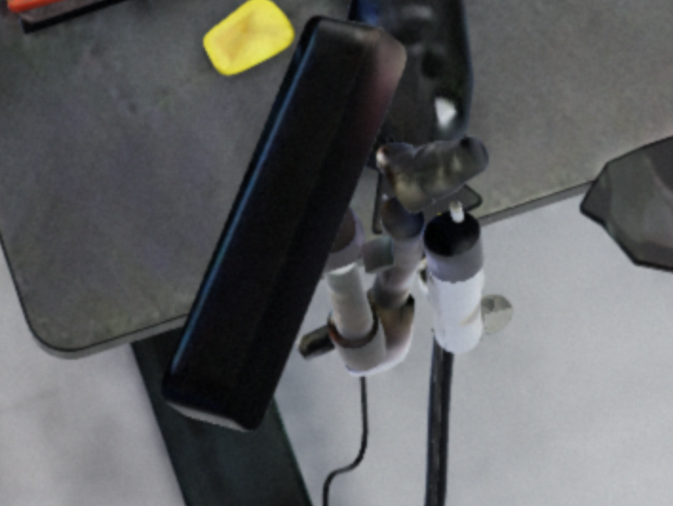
Question: When you look at this picture and think about how far things are from the camera, which would you say is nearer, the small yellow slab near (x=232, y=46) or the spot at (x=246, y=250)?
Answer: the spot at (x=246, y=250)

Question: How far does the camera sit from the spot at (x=423, y=320)? A rough figure will do.
Answer: about 310 cm

Question: Compute the depth of the spot at (x=481, y=489) in camera coordinates. A rough figure will do.
Answer: about 307 cm

